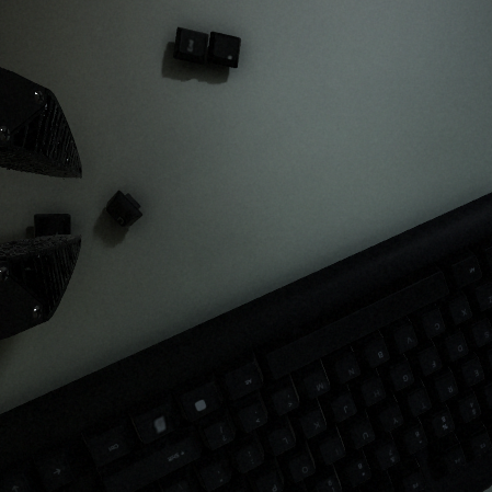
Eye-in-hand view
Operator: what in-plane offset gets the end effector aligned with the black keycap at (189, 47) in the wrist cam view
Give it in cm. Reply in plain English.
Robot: About 4.9 cm to the right and 8.7 cm up.
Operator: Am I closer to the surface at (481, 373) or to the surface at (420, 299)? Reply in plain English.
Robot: It's the surface at (420, 299).
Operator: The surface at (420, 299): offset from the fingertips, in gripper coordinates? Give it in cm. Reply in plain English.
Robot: In the tool frame, the offset from the fingertips to the surface at (420, 299) is 17.7 cm to the right, 5.2 cm down and 5.3 cm forward.
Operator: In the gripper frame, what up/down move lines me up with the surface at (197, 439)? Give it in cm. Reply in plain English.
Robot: The gripper's vertical error to the surface at (197, 439), expressed in its own frame, is 11.9 cm down.
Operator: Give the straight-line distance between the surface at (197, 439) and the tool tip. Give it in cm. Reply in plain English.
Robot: It's 13.4 cm.
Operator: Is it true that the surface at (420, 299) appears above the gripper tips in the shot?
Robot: No.
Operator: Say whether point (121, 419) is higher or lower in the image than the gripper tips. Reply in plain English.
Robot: Point (121, 419) is lower in the image.
